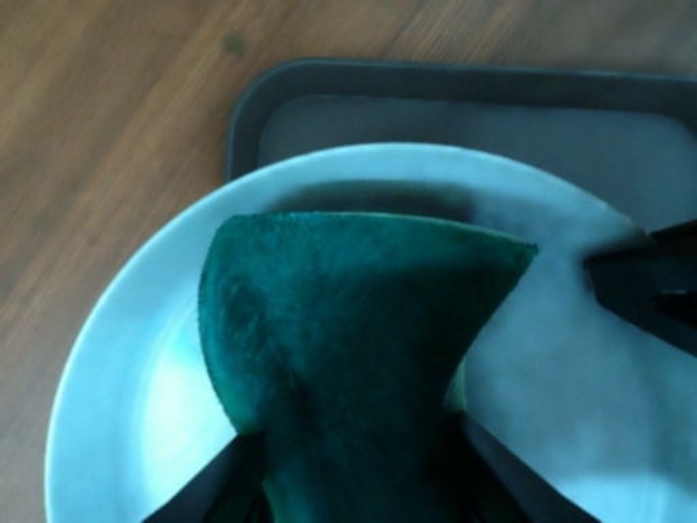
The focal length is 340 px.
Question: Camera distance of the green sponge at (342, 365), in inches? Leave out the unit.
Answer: 2.9

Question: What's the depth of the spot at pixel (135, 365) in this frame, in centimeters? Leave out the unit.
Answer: 10.4

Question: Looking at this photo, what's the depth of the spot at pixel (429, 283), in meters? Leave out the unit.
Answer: 0.071

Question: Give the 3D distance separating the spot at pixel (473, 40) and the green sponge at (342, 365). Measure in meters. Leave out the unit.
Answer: 0.219

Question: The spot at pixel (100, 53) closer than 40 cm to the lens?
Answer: Yep

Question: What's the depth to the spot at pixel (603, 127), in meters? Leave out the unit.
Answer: 0.204

